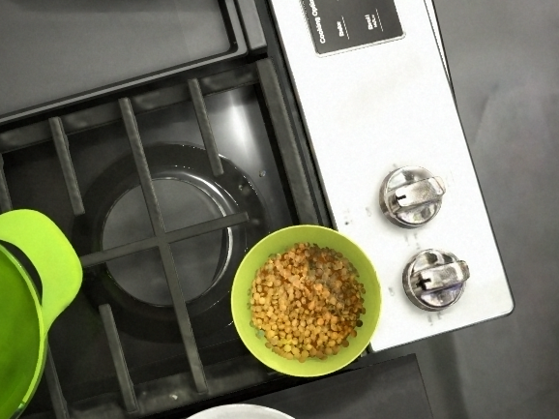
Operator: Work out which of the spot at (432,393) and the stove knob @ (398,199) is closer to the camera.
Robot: the stove knob @ (398,199)
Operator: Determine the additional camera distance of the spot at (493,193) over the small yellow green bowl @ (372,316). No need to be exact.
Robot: approx. 3 ft
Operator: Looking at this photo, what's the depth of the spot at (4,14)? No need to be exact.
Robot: approx. 5 ft
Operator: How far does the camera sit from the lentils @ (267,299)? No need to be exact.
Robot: approx. 5 ft
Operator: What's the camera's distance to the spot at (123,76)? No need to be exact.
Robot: approx. 5 ft
